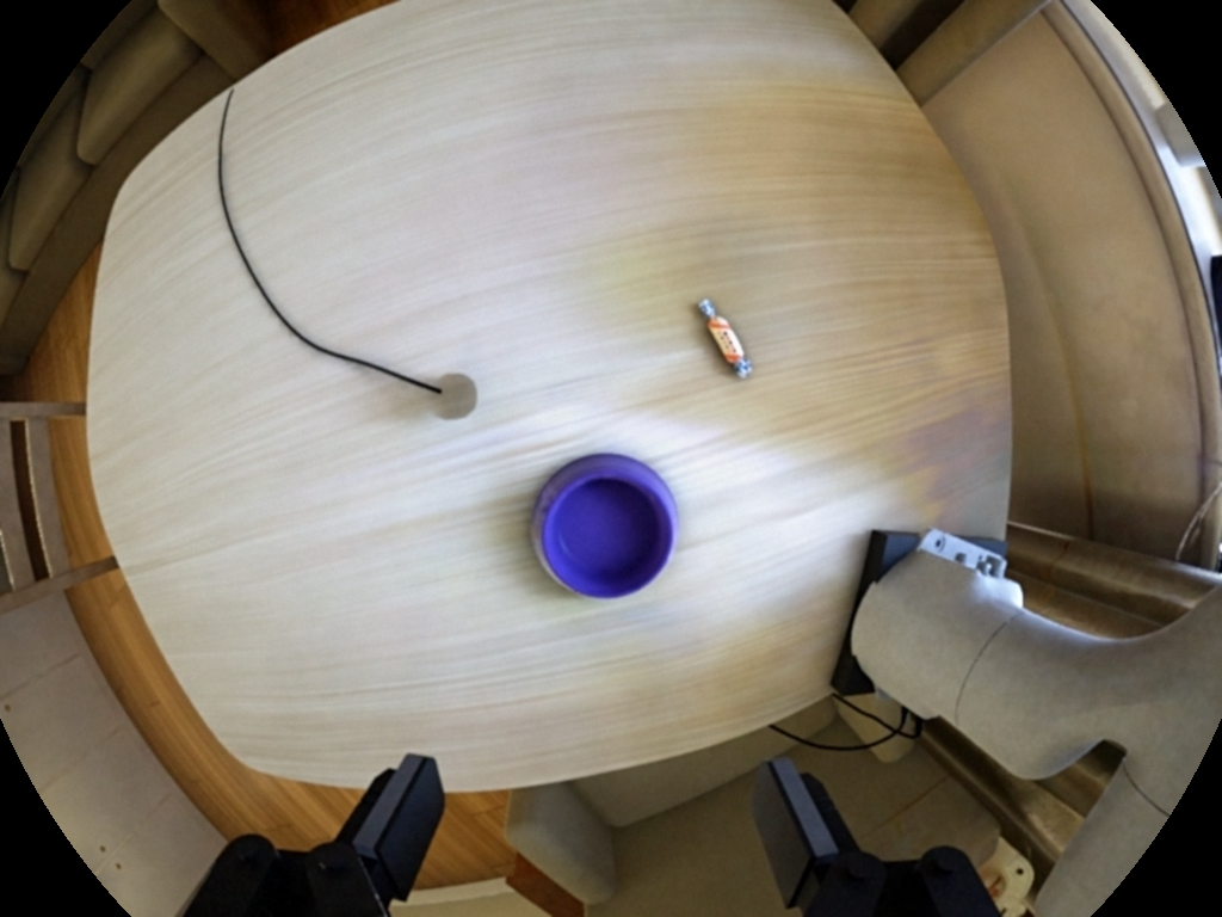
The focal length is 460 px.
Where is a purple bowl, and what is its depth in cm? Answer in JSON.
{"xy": [578, 528], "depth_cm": 36.6}
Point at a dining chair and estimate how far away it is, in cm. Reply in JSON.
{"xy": [104, 566], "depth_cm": 54.3}
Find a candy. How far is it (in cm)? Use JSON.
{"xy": [720, 333], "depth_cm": 34.9}
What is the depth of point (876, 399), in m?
0.38
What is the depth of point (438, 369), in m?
0.35
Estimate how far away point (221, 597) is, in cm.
35.0
